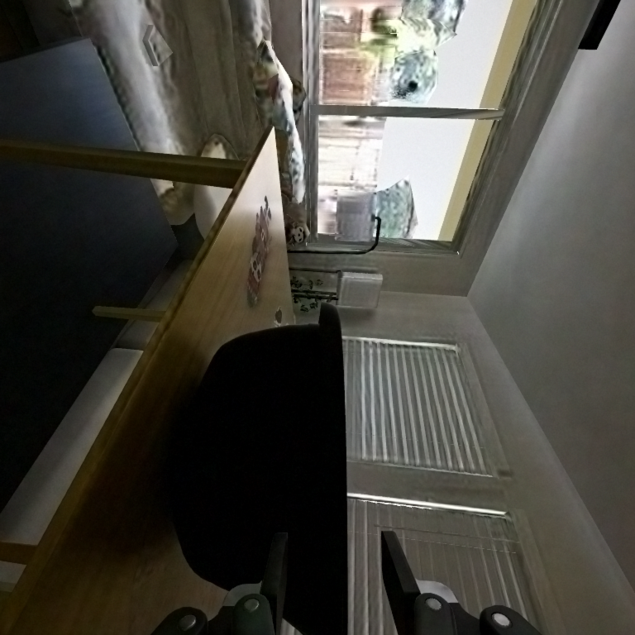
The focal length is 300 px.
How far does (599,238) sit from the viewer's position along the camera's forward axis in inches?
53.31

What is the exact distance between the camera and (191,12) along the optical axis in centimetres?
105.4

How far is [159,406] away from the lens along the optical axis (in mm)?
207

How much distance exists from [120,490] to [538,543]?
5.912 ft

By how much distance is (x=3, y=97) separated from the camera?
1.794 feet

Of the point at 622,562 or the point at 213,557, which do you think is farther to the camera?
the point at 622,562

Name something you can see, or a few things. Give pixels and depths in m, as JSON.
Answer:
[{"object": "black hat", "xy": [255, 470], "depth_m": 0.201}]

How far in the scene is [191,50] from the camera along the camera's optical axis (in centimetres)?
113.3

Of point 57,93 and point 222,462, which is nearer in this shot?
point 222,462

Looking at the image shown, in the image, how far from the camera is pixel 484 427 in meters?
1.679

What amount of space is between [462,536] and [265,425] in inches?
62.03

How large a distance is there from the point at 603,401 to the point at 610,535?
1.875 ft

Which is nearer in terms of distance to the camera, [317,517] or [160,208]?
[317,517]

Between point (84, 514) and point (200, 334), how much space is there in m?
0.140

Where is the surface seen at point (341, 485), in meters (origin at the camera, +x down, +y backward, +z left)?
(0.091, -0.162, -0.013)

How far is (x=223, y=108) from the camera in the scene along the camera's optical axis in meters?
1.247

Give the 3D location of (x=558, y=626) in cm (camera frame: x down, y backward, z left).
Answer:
(115.0, -111.1, -89.8)

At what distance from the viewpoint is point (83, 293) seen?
754mm
